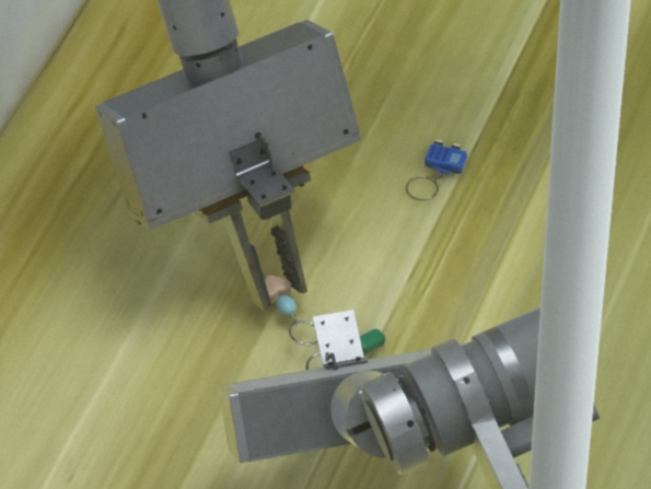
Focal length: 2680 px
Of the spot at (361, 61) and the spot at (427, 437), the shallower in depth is the spot at (427, 437).
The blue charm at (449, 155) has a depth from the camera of 2.0 metres.
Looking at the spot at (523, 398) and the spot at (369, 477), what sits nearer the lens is the spot at (523, 398).
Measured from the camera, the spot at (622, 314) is 1.9 metres away.
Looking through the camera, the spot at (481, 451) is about 1.5 metres away.
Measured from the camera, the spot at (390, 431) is 1.5 metres away.
